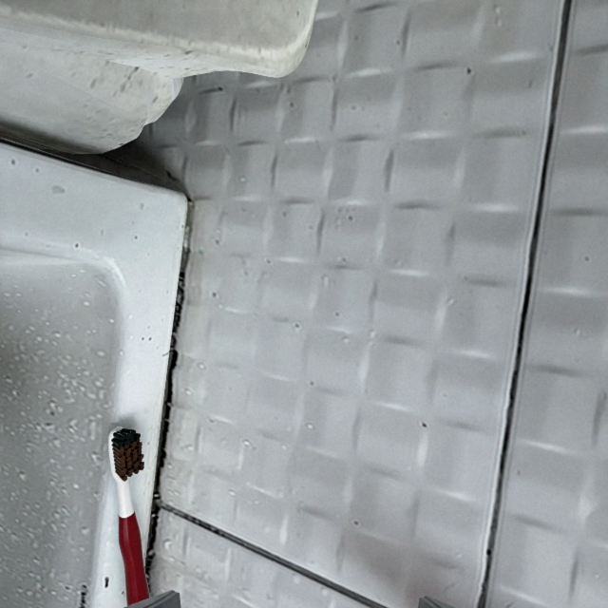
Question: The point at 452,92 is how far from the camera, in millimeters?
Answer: The depth is 271 millimeters.

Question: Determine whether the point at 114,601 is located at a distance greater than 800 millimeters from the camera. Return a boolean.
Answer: False

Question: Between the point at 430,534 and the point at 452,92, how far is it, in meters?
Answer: Straight line: 0.222 meters.

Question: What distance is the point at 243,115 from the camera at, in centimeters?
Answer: 34.3 centimeters or so.

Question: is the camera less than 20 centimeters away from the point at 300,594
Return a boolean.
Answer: False

